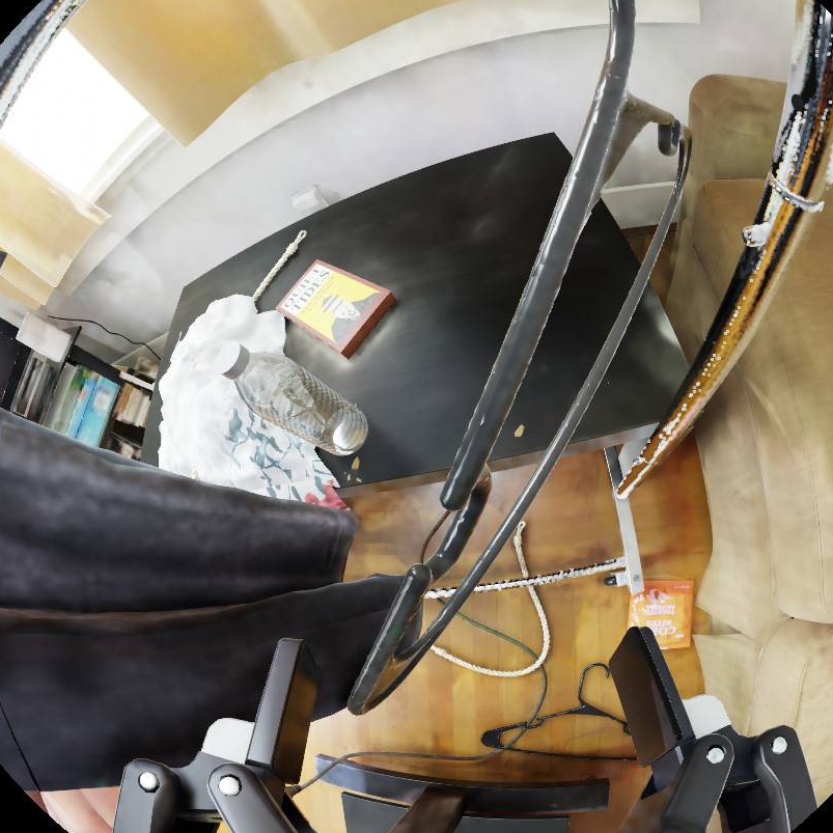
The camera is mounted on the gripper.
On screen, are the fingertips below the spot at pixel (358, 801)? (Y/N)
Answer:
N.
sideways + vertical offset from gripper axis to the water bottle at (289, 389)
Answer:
Left by 5.1 inches, down by 0.6 inches.
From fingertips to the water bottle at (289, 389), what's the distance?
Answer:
10.3 inches.
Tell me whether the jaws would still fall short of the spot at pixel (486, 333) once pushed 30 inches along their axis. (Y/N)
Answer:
N.
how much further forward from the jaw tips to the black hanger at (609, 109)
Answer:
0.6 inches.
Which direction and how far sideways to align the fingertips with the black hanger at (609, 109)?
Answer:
Right by 1.1 inches.
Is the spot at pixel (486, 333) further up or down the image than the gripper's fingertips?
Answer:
Up.
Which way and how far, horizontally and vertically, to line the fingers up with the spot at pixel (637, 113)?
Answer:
Right by 1.9 inches, up by 5.7 inches.
